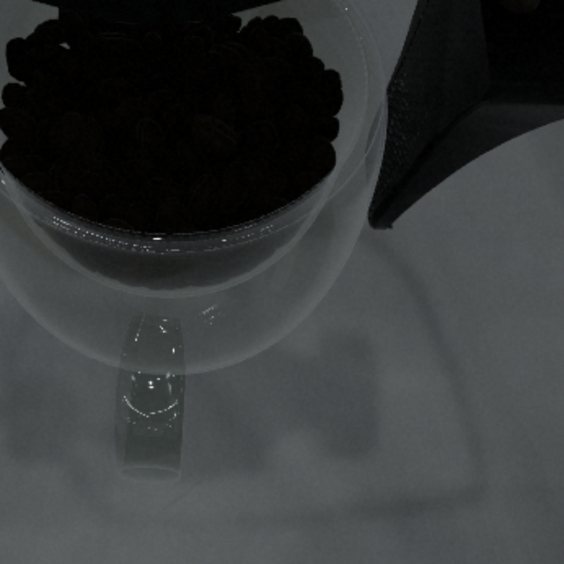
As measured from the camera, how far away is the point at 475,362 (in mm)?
354

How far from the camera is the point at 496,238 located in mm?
387

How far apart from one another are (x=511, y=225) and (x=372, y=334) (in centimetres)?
9.5

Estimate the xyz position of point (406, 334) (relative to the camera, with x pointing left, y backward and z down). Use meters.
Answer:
(-0.058, -0.358, 0.025)

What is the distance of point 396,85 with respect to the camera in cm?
17.7

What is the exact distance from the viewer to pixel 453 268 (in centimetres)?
37.7

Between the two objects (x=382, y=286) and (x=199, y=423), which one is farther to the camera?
(x=382, y=286)

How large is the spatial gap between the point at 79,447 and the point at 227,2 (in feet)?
0.837

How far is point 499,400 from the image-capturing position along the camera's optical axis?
0.346 meters

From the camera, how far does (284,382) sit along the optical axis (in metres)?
0.341

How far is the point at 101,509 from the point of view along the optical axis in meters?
0.307

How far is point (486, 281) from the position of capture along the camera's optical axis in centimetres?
37.5

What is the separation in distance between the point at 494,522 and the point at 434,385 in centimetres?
6.4

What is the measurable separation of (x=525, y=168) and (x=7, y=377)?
0.280 metres

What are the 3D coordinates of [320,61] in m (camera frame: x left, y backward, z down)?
(-0.008, -0.178, -0.050)

